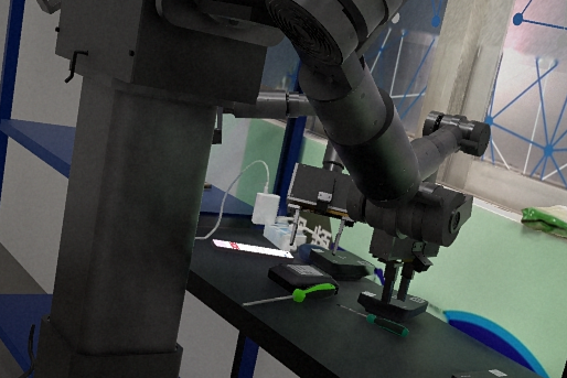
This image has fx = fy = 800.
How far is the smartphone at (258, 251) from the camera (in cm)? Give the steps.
Real span ≈ 17.6 cm
Edges: (211, 244), (293, 257)
Span in pixels = √((293 - 211)² + (257 - 244)²) = 83 px
Distance = focal length × real span / span in pixels = 800 × 17.6 / 83 = 169.6 cm
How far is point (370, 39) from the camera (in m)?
0.794
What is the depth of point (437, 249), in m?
1.442
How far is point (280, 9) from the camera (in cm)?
73.2
